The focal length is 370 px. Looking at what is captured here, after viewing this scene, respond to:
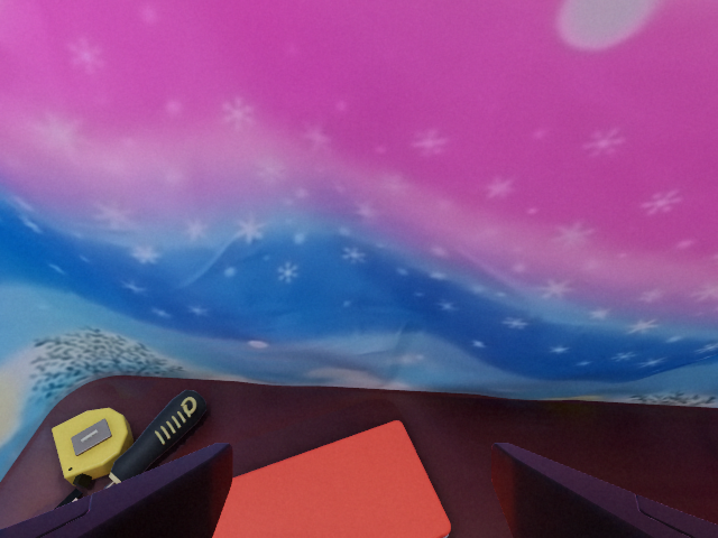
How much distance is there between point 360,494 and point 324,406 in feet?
0.334

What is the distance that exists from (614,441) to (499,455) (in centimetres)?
41.5

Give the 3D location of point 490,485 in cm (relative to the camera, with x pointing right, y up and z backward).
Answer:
(12.6, -20.7, -35.7)

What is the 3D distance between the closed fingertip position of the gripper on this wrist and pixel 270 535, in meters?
0.269

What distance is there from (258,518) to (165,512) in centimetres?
29.3

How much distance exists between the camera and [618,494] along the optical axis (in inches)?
2.46

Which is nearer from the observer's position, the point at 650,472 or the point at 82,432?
the point at 82,432

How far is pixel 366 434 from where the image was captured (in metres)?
0.364

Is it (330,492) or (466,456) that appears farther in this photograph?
(466,456)

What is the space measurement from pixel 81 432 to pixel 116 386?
0.069 m

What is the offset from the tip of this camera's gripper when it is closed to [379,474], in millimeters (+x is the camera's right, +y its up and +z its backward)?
(18, -135, -242)

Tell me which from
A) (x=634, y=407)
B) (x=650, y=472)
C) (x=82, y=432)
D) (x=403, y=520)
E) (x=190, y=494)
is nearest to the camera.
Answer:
(x=190, y=494)

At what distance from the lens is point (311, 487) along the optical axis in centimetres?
32.6

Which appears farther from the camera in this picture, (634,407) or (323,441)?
(634,407)

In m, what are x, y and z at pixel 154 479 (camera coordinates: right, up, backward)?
(-0.038, -0.039, -0.070)

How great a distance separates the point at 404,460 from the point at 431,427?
2.34 inches

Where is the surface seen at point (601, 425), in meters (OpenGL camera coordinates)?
(0.267, -0.172, -0.411)

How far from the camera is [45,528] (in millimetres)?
51

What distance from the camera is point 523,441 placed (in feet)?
1.286

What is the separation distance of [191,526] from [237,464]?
32.3cm

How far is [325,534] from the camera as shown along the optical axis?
0.301 metres

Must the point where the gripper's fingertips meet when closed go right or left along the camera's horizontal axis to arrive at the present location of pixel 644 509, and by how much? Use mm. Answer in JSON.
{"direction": "right", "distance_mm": 43}

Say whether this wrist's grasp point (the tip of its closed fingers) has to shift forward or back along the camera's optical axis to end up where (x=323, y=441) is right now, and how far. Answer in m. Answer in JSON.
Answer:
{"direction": "forward", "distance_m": 0.282}

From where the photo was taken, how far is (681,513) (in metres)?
0.056

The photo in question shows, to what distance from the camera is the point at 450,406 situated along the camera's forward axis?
0.416 meters

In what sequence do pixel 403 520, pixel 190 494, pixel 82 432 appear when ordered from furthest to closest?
pixel 82 432 → pixel 403 520 → pixel 190 494

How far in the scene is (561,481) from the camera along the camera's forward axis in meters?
0.068
